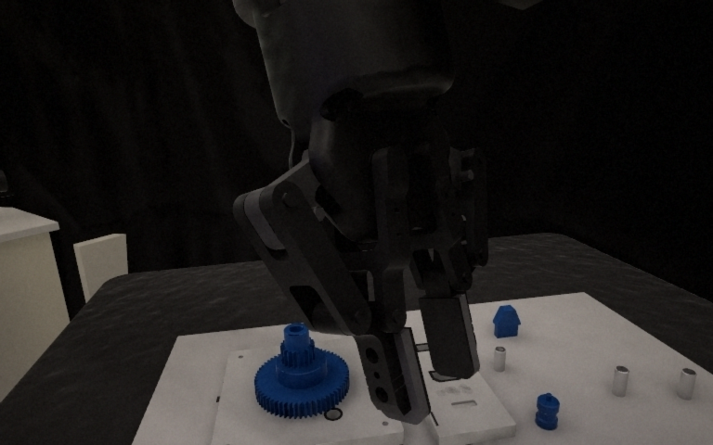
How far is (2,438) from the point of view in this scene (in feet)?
0.916

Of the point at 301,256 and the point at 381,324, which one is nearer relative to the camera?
the point at 301,256

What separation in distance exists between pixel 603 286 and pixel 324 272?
1.389 ft

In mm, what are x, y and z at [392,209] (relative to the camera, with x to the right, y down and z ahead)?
(13, -5, 163)

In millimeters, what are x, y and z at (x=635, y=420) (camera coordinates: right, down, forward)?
(169, 120, 269)

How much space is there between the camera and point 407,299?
1.473 feet

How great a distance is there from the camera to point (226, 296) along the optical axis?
18.55 inches

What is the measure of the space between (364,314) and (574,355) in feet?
0.837

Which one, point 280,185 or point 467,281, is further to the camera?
point 467,281

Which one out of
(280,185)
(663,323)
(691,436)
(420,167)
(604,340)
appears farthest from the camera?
(663,323)

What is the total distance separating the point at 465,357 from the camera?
198 millimetres

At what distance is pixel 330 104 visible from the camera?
0.157 meters

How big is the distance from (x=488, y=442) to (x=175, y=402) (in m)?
0.202

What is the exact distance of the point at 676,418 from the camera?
269 mm

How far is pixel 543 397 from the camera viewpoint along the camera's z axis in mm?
267

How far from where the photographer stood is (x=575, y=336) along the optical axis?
36.1cm

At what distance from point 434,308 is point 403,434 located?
9.6cm
